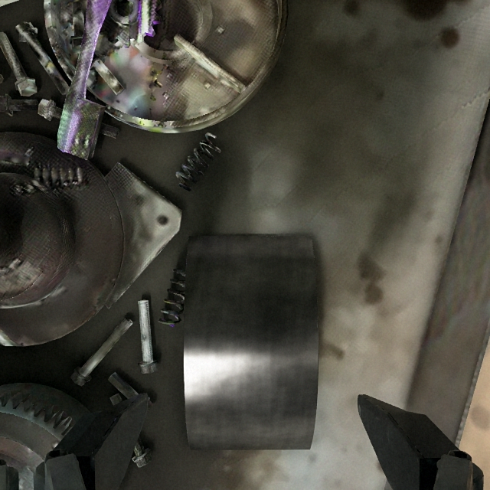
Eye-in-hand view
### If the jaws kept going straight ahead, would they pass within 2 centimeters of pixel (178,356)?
no

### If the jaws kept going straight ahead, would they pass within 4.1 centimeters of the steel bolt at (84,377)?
no

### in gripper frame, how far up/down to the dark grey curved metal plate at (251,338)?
up by 1.7 centimeters

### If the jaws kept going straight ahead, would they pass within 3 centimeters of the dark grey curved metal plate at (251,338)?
yes

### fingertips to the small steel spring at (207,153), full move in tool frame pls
left by 2.2 centimeters, up by 10.5 centimeters, forward by 3.9 centimeters

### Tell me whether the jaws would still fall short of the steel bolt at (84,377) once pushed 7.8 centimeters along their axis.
no

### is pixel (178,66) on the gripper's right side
no

